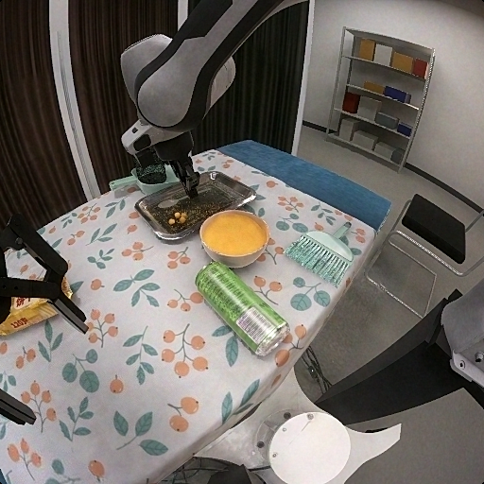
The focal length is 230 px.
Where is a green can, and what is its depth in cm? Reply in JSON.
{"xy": [252, 328], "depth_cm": 26.9}
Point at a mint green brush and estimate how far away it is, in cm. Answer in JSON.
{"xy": [338, 247], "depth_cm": 44.0}
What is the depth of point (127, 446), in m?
0.182
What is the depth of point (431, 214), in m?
1.036
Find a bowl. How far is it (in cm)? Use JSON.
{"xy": [235, 233], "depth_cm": 41.2}
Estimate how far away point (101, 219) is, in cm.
48.7
